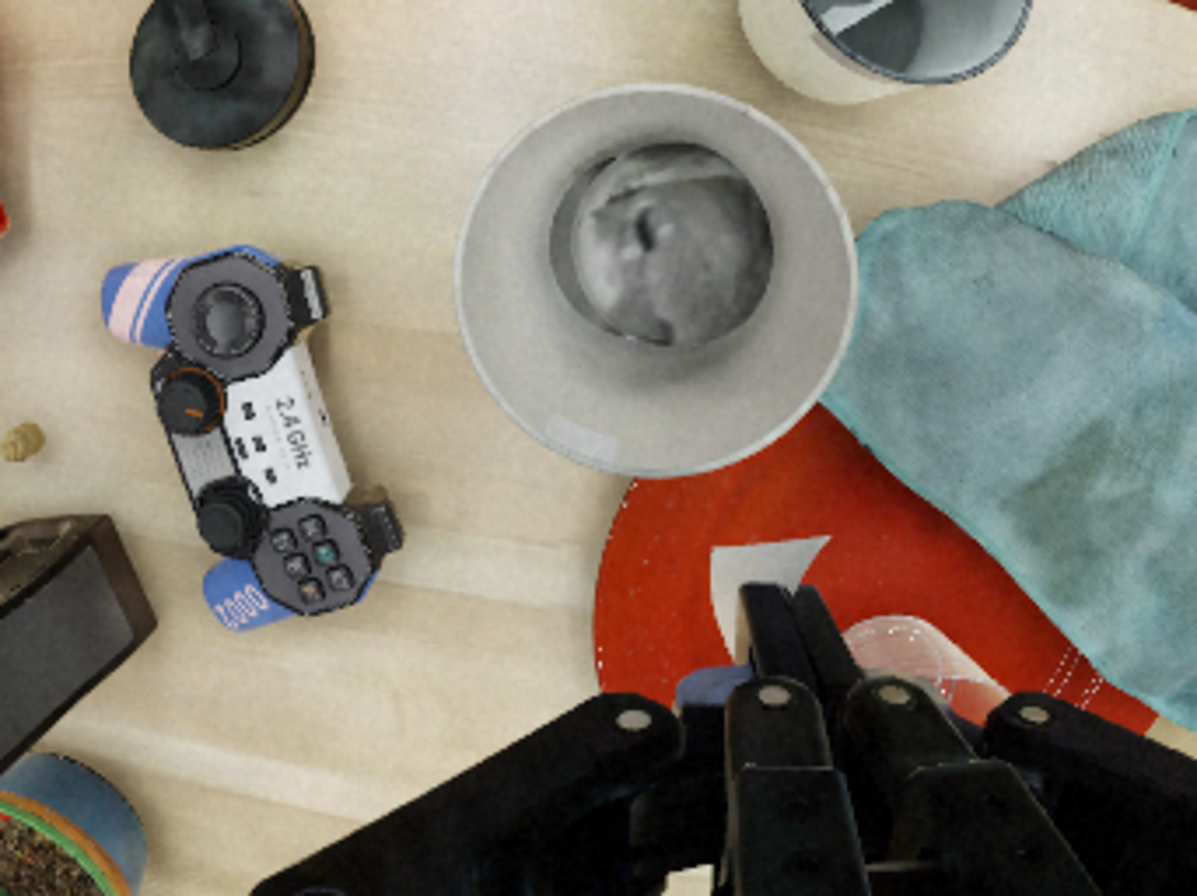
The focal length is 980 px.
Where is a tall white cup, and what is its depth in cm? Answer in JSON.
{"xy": [547, 313], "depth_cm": 32.6}
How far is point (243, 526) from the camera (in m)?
0.334
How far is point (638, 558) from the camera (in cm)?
35.9
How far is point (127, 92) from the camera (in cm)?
33.5
